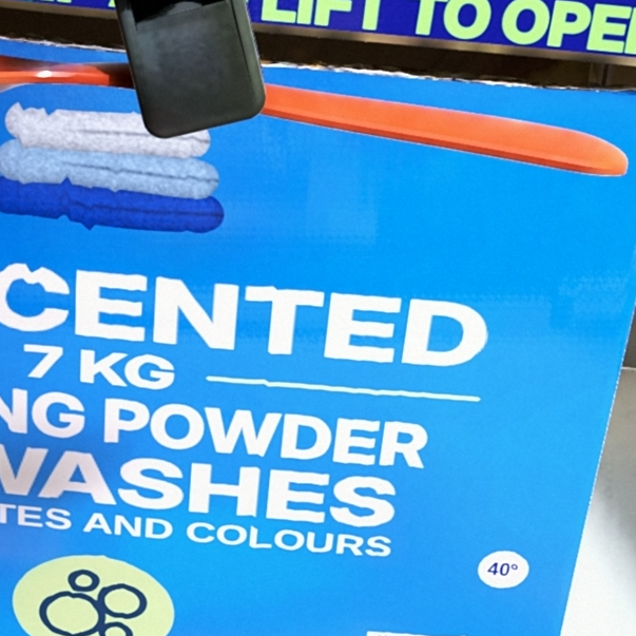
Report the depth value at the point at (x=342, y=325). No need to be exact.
The depth is 57 centimetres.
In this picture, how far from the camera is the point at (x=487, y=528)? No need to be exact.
Around 62 centimetres.
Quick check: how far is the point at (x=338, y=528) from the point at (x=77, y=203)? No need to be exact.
About 14 centimetres.
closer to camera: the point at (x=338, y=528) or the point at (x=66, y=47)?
The point at (x=66, y=47).
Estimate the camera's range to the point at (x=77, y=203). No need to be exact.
It's roughly 55 centimetres from the lens.
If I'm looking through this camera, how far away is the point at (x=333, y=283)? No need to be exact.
Approximately 56 centimetres.
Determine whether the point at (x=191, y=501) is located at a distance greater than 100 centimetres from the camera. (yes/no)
no
